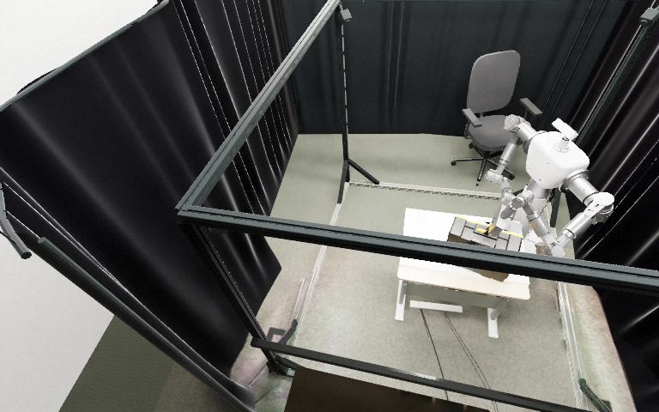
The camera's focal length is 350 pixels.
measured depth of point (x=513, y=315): 269cm.
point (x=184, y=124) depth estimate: 165cm.
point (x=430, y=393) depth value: 239cm.
